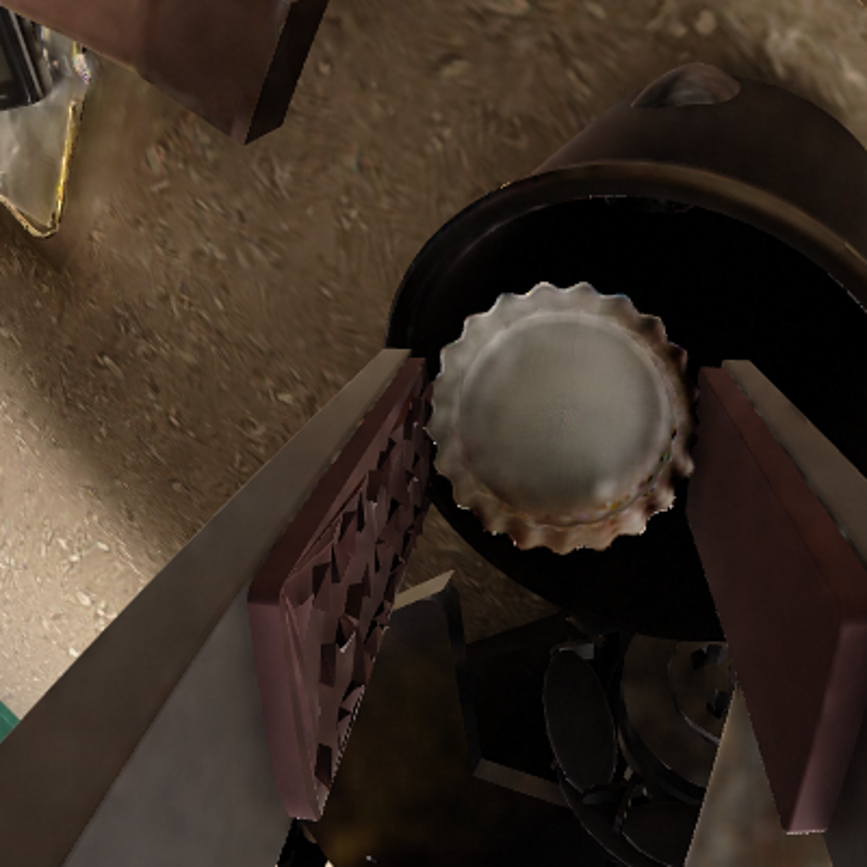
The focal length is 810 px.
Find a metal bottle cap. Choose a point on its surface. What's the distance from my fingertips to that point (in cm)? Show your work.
Where the fingertips would meet: pixel (564, 438), depth ≈ 9.7 cm
Metal bottle cap: pixel (616, 441), depth ≈ 9.8 cm
Forward = object depth − fingertip depth = 9.8 − 9.7 = 0.1 cm
Right of the fingertips ≈ 0.6 cm
Down from the fingertips ≈ 0.0 cm
Distance = √(forward² + right² + down²) = √(0.1² + 0.6² + 0.0²) = 0.6 cm
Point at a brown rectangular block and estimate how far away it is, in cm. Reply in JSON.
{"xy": [228, 33], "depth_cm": 18.1}
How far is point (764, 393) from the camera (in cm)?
8.1
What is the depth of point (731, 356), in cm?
27.6
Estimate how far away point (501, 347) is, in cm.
9.8
